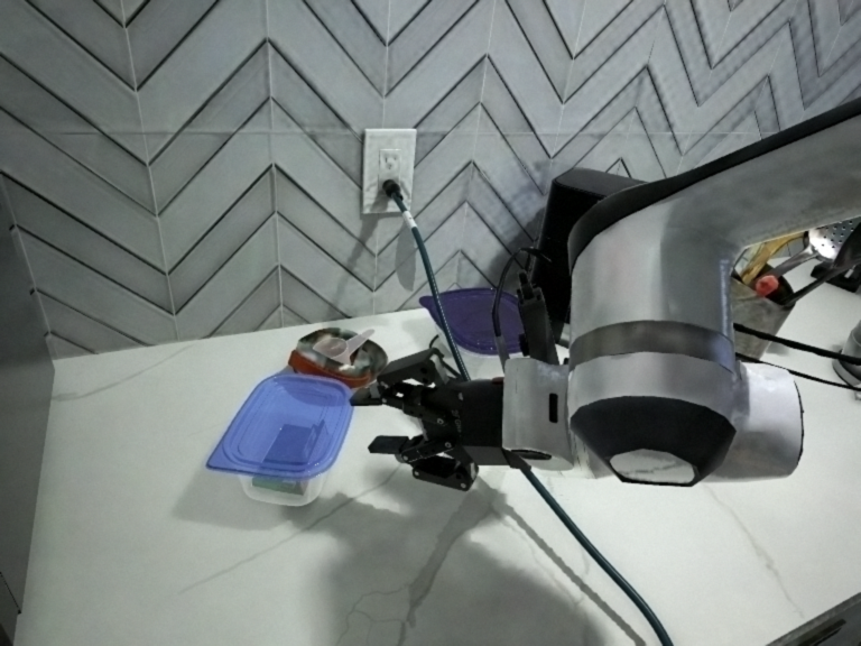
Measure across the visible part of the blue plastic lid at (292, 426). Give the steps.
Actual size ≈ 11.9 cm
Opposite edges: (233, 418), (346, 435)
Size in the image = √((346 - 233)² + (435 - 418)²) = 114 px
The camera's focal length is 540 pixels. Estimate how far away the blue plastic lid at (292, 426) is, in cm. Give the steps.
Depth = focal length · actual size / size in the image = 540 · 11.9 / 114 = 56.4 cm
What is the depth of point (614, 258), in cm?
32.7
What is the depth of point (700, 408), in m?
0.28
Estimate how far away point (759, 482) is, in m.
0.67
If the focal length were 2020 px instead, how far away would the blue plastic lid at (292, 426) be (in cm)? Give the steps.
Depth = focal length · actual size / size in the image = 2020 · 11.9 / 114 = 210.9 cm
